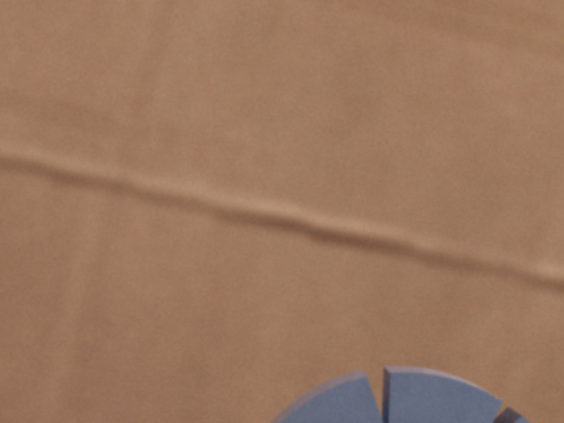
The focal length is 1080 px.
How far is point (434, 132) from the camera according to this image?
241 millimetres

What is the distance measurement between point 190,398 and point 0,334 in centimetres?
4.5

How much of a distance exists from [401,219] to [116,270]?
0.212 feet

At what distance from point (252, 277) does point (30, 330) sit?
51mm

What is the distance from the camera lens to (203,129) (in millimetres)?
241

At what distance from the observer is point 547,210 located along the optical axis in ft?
0.793

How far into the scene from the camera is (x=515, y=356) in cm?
24.1

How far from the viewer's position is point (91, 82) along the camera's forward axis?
240 mm

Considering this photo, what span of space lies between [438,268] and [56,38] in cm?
9.9

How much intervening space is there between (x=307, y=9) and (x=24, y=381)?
0.104m

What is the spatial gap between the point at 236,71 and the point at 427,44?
43mm

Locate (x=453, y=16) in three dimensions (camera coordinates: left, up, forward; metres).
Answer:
(-0.038, 0.044, 0.241)

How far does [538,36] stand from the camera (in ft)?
0.793

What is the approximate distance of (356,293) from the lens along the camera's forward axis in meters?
0.241

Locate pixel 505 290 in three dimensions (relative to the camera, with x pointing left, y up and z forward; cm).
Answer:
(-5.0, -1.8, 24.1)

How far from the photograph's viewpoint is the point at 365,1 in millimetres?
241

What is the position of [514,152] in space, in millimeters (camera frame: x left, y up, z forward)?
(-52, 13, 242)

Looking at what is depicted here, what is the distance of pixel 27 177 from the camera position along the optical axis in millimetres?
240
